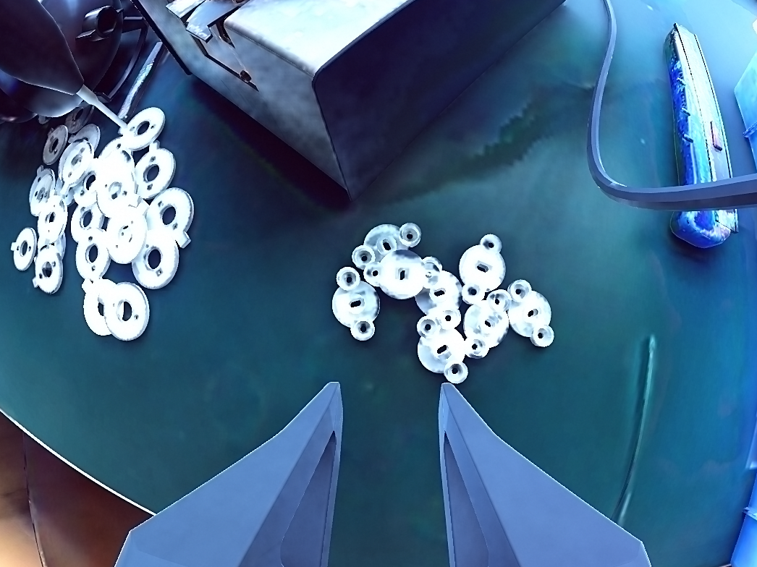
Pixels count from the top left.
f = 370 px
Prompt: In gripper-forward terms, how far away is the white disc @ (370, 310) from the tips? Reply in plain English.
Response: Looking down the gripper's axis, the fingertips are behind the white disc @ (370, 310) by 4.1 cm.

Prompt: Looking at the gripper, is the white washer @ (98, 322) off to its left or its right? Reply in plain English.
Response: In the photo, the white washer @ (98, 322) is found to the left of the gripper.

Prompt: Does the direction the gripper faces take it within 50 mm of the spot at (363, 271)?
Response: yes

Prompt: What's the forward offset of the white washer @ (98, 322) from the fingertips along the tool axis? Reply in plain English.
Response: In the pointing direction, the distance still to close between the jaws and the white washer @ (98, 322) is 3.4 cm.

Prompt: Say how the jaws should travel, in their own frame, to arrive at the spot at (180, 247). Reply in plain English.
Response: Using the gripper's own axes, the move from the fingertips to the spot at (180, 247) is 9.6 cm to the left, 2.7 cm up and 5.8 cm forward.

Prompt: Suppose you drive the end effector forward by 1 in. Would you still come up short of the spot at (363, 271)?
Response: yes

